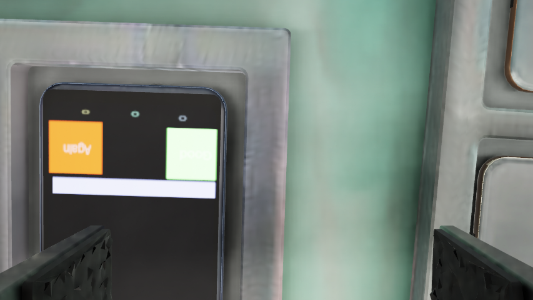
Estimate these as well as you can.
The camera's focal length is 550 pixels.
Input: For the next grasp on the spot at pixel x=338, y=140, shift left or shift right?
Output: Right
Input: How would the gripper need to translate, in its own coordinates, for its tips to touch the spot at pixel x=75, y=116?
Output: 7.7 centimeters left, then 4.3 centimeters up, then 6.2 centimeters forward
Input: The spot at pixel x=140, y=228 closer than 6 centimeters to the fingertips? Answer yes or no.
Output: No
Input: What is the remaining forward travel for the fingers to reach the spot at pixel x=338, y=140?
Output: 7.6 centimeters
